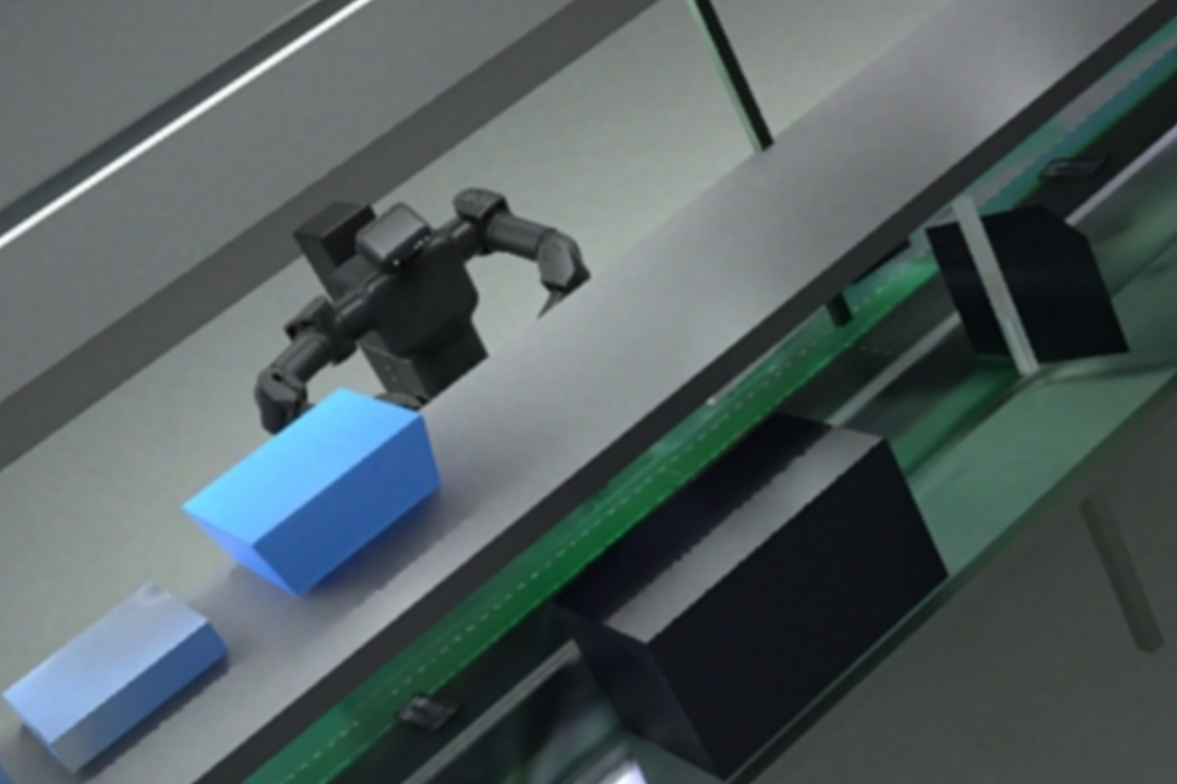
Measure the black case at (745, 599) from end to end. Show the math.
True span ≈ 62.7 cm
Endpoints: (615, 709), (901, 470)
Span in pixels = √((901 − 615)² + (709 − 470)²) = 373 px
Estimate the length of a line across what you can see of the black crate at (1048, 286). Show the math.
True span ≈ 31.4 cm
Endpoints: (1024, 206), (1084, 357)
Span in pixels = √((1084 − 1024)² + (357 − 206)²) = 162 px
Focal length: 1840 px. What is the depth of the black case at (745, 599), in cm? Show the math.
Distance = focal length × true span / span in pixels = 1840 × 62.7 / 373 = 309.3 cm
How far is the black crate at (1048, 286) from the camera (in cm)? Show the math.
Distance = focal length × true span / span in pixels = 1840 × 31.4 / 162 = 356.6 cm
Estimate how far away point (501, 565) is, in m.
3.05
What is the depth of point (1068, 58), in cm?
355.7
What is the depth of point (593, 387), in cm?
333.6
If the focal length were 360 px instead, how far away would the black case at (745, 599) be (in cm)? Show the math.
Distance = focal length × true span / span in pixels = 360 × 62.7 / 373 = 60.5 cm
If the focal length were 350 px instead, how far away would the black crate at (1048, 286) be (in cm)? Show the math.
Distance = focal length × true span / span in pixels = 350 × 31.4 / 162 = 67.8 cm
